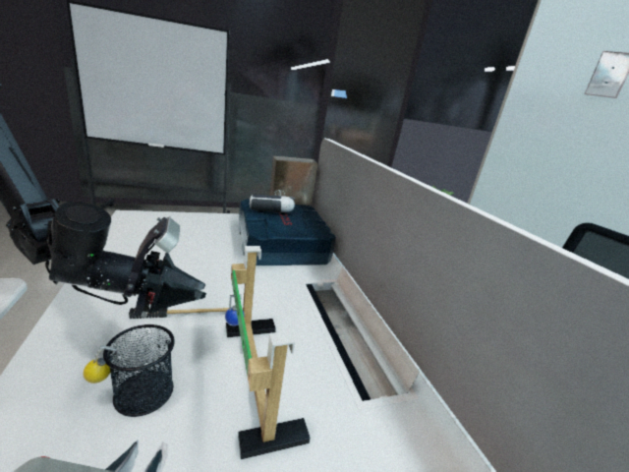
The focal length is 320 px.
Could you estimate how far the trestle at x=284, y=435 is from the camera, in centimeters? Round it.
It's about 46 cm away.

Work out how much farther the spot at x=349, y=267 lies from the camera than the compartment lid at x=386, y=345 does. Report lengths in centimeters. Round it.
26 cm farther.

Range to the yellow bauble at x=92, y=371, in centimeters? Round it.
Roughly 44 cm from the viewpoint.

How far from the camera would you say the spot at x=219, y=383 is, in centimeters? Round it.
About 54 cm.

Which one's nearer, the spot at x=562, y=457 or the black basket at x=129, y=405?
The closer one is the spot at x=562, y=457.

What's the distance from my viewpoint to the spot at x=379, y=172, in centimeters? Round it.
Roughly 75 cm.

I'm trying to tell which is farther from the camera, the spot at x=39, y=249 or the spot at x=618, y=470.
Looks like the spot at x=39, y=249.

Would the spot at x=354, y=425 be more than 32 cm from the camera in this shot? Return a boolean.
True

